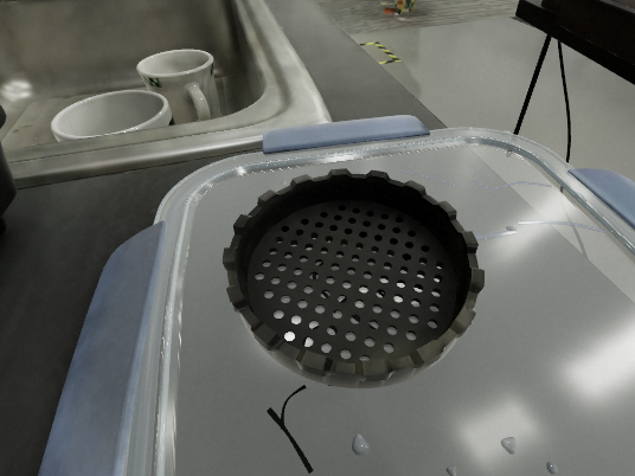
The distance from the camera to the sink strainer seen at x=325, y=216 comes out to 0.136 m.
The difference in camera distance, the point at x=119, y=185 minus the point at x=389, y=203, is 0.053 m.
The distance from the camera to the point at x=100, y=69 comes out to 0.616 m.
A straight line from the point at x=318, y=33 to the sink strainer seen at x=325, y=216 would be 0.289 m long.
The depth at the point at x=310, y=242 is 0.125 m.
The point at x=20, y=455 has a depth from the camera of 0.102 m.
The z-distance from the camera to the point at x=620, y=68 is 0.297 m.
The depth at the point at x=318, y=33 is 0.357 m.
